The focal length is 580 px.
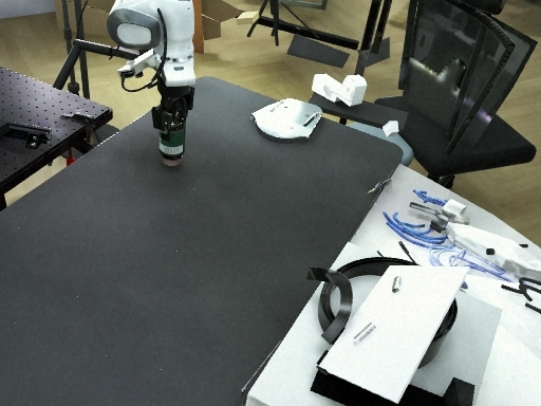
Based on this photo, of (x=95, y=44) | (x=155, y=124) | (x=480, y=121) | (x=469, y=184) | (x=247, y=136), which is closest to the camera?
(x=155, y=124)

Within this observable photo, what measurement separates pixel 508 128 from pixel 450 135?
310mm

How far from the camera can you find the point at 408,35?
221.5 centimetres

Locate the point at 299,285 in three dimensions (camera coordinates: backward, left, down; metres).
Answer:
(-1.219, -0.061, 0.173)

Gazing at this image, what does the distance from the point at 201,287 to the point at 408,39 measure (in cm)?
146.5

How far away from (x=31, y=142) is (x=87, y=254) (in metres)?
0.428

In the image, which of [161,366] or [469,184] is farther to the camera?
[469,184]

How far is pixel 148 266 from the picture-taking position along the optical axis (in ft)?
3.972

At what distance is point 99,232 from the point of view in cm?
127.2

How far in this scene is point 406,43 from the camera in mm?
2236

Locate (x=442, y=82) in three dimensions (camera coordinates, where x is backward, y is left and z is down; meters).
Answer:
(-2.197, -0.646, -0.451)

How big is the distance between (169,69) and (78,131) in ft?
1.424

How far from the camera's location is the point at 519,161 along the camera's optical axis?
7.294ft

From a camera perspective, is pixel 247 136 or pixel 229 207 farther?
pixel 247 136

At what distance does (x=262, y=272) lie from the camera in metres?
1.237

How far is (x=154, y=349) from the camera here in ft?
3.475

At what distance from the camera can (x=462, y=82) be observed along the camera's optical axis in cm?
205.8
